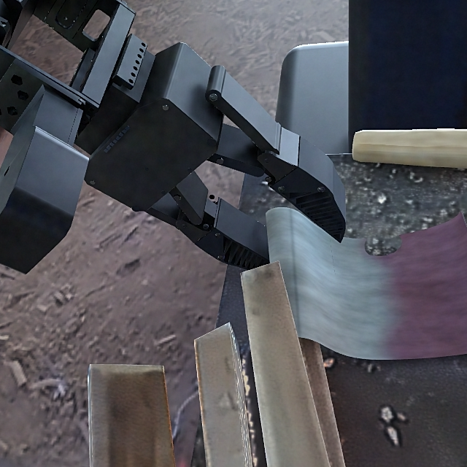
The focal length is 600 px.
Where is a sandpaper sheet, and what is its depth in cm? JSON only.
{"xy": [379, 307], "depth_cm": 38.3}
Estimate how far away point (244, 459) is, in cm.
32.4
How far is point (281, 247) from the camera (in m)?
0.370
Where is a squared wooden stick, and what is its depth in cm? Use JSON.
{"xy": [231, 417], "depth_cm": 33.8}
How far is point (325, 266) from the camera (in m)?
0.393
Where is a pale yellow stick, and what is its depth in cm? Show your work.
Pixel: (455, 146)
Endpoints: (435, 129), (435, 167)
Size in the image = 167 − 129 = 38 px
Real size ≈ 2.7 cm
Distance = focal length × real size / size in the image = 600 × 2.7 / 38 = 42.6 cm
